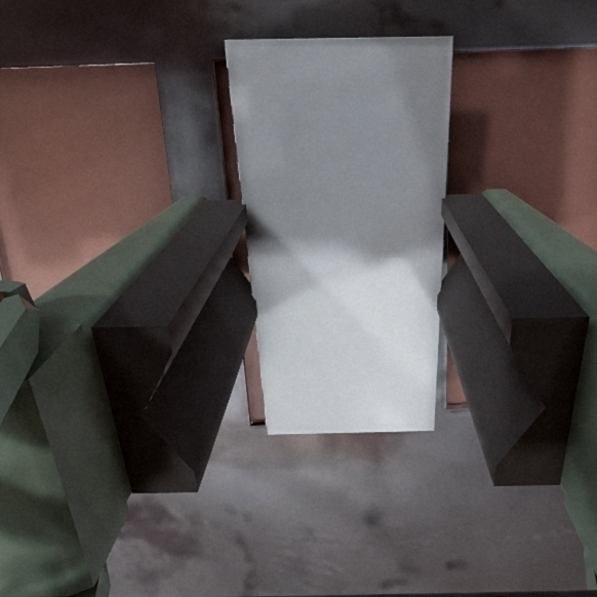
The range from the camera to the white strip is 4.0 in.
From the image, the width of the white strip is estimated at 1.4 in.
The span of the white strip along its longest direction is 2.9 in.
